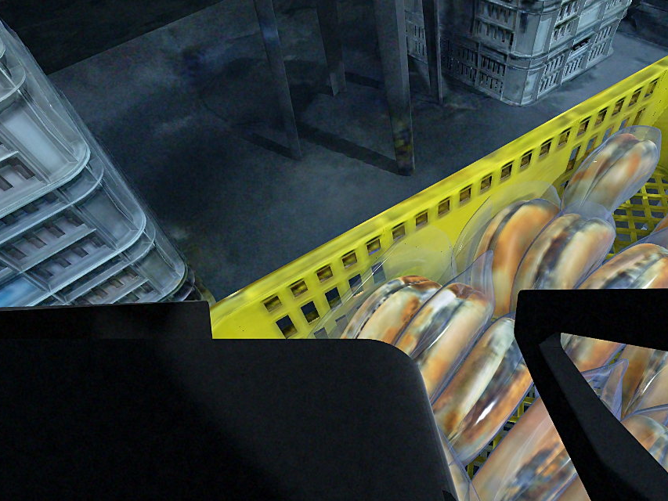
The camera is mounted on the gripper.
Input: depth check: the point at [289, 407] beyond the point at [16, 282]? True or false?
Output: false
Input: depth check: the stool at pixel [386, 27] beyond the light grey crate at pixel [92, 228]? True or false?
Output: true
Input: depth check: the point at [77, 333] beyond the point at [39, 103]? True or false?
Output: false
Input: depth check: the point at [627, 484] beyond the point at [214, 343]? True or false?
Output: true
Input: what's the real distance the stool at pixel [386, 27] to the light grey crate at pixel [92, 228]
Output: 590 mm
